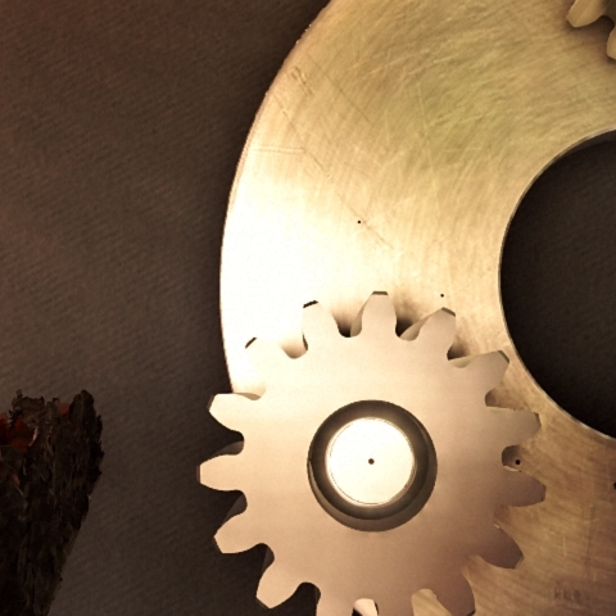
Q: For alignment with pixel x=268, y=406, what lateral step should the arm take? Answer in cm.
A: 1.1 cm left
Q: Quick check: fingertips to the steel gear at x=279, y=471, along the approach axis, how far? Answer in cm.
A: 0.5 cm
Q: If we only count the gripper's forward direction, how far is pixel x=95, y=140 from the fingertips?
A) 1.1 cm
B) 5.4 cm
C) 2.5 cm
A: B
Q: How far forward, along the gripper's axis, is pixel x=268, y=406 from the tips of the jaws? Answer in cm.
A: 0.8 cm
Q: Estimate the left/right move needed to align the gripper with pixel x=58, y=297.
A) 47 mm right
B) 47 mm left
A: B
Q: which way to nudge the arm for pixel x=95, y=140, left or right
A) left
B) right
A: A
